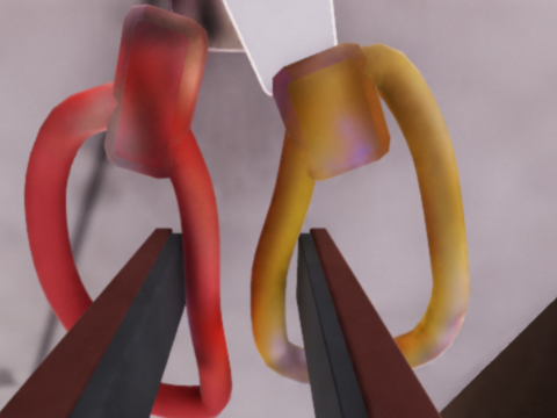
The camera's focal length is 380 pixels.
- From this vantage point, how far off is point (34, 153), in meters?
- 0.081 meters
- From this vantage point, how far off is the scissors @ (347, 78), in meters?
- 0.078 meters
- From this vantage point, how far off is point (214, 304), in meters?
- 0.097 meters
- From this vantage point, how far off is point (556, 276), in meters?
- 0.174 meters
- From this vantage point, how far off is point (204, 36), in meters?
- 0.076 meters
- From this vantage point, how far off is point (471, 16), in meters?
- 0.128 meters
